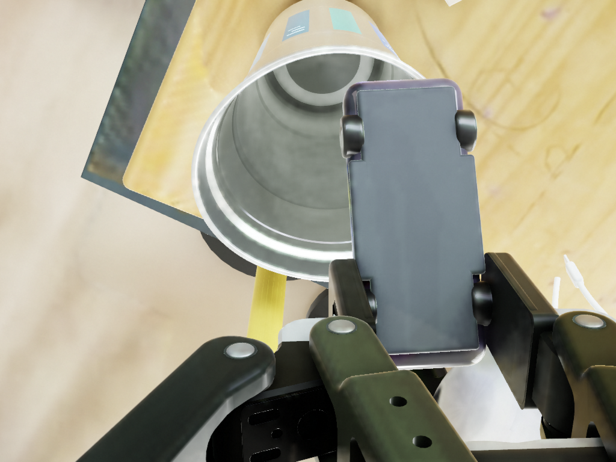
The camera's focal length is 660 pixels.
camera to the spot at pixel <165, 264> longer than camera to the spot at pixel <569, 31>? yes
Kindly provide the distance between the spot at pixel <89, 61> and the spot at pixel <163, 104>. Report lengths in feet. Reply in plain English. Estimated: 3.6 feet.
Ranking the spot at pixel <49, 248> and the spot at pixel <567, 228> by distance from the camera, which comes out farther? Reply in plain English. The spot at pixel <49, 248>, it's more distant.
